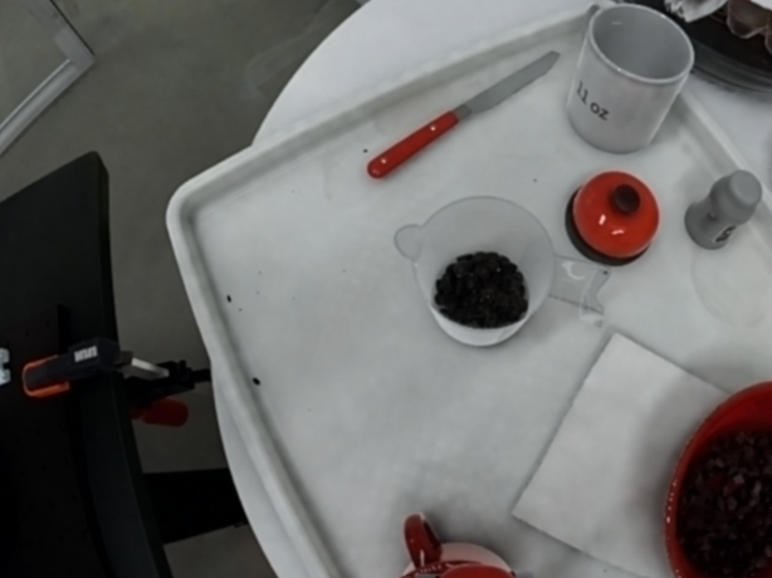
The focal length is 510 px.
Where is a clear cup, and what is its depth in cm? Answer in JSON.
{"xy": [490, 231], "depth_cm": 33.3}
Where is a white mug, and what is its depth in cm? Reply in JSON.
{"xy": [643, 59], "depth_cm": 38.0}
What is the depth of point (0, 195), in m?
1.262
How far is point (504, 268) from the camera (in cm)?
35.0
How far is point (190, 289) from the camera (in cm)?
34.3
